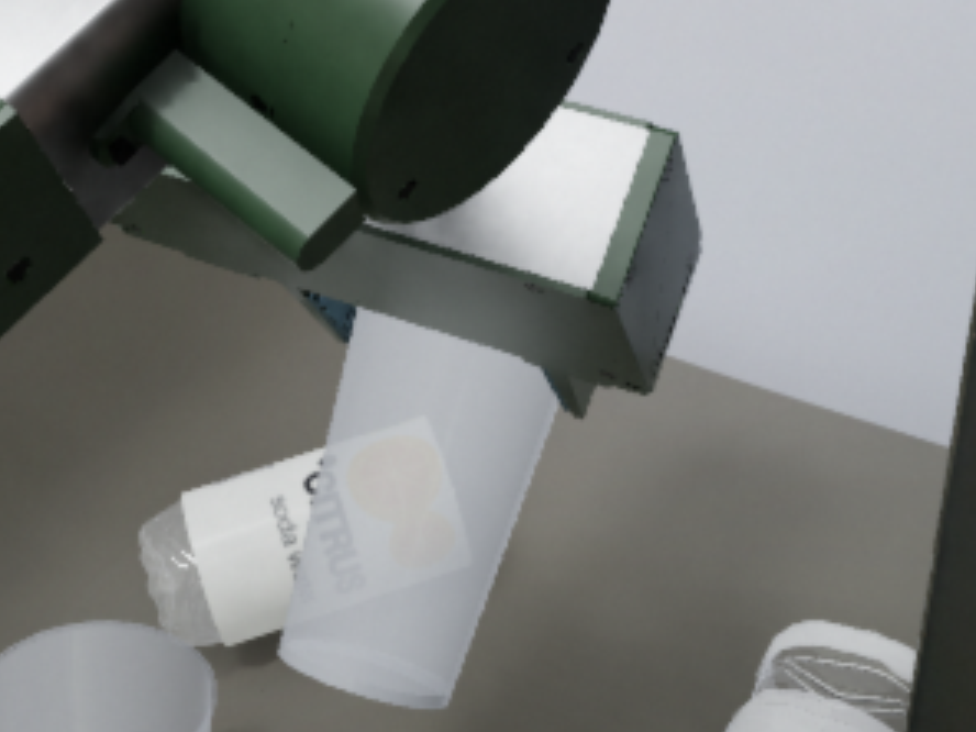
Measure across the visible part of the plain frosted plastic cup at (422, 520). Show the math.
Physical size ≈ 6.0 cm
Opposite edges: (317, 487), (507, 547)
Apparent size = √((507 - 317)² + (547 - 487)²) = 199 px
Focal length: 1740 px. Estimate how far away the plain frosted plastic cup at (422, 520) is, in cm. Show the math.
Depth = focal length × physical size / apparent size = 1740 × 6.0 / 199 = 52.5 cm
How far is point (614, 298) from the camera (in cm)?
36.6
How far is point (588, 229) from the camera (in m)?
0.373
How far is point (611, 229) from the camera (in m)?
0.372
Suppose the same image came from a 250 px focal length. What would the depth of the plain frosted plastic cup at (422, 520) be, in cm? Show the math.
Depth = focal length × physical size / apparent size = 250 × 6.0 / 199 = 7.5 cm
